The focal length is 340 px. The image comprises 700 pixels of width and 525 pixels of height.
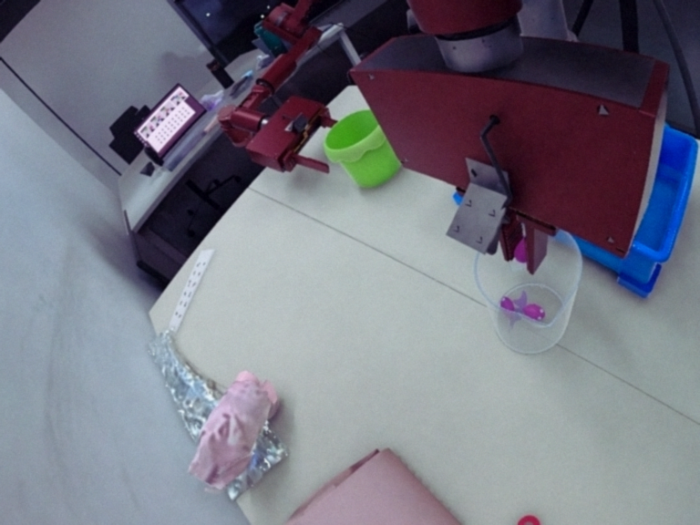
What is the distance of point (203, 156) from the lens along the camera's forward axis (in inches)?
47.92

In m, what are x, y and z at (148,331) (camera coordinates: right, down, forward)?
(-0.455, 0.155, 0.663)

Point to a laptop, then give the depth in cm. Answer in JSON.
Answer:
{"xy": [168, 114], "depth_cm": 128.2}

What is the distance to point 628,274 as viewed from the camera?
0.279 m

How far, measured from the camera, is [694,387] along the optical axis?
0.641 ft

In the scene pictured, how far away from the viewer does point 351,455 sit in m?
0.346

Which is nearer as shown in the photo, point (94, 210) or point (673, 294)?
point (673, 294)

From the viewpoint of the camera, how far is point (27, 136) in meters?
0.928

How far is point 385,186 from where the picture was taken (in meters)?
0.563

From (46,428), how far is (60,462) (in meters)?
0.044

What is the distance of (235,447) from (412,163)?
332mm

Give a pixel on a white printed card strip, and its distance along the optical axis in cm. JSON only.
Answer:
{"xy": [190, 293], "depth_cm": 68.1}

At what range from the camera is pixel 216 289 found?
0.643 meters

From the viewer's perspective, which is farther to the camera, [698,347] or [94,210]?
[94,210]

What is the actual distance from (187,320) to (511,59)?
69.4 centimetres

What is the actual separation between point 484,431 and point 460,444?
0.090 feet

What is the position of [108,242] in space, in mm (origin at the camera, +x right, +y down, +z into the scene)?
(-796, -65, 927)

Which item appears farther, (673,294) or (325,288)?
(325,288)

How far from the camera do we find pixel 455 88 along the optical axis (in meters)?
0.131

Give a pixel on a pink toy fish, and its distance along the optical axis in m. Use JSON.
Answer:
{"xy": [532, 311], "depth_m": 0.321}
